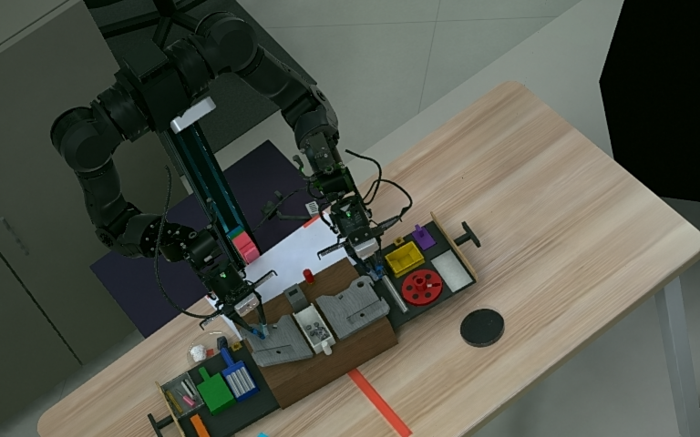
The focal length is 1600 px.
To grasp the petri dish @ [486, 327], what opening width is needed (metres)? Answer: 0.09
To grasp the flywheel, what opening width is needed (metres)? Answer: 0.08
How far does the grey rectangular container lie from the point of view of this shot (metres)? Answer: 3.02
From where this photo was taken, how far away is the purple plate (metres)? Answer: 3.06
